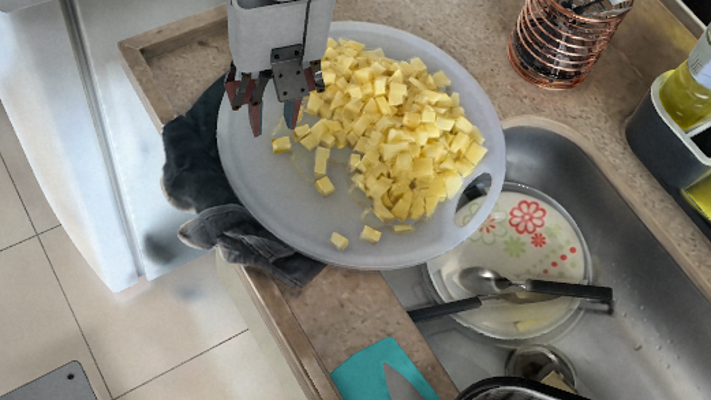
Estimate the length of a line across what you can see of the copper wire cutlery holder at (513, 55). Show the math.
Actual size: about 10.6 cm
Edge pixels: (520, 13), (600, 56)
Size in pixels = sqrt((600 - 520)^2 + (56 - 13)^2) = 91 px
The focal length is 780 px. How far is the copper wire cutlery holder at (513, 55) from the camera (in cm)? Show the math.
Distance = focal length * actual size / size in pixels = 780 * 10.6 / 91 = 90.9 cm
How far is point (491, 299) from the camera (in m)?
0.93
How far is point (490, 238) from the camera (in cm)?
97.8
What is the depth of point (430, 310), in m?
0.91
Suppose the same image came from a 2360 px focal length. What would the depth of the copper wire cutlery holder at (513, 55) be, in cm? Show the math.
Distance = focal length * actual size / size in pixels = 2360 * 10.6 / 91 = 274.9 cm
